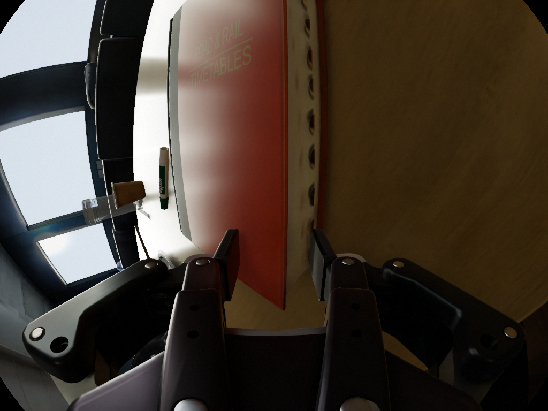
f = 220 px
Tell me the distance between the green marker near 162,161 and the brown paper cup near 126,189.
Around 27.3 centimetres
Could you tell me how far apart pixel 126,29 and pixel 178,107 really are?
Around 160.4 centimetres
Could you tell me how far apart pixel 228,213 and pixel 240,1 really are?
Around 13.4 centimetres
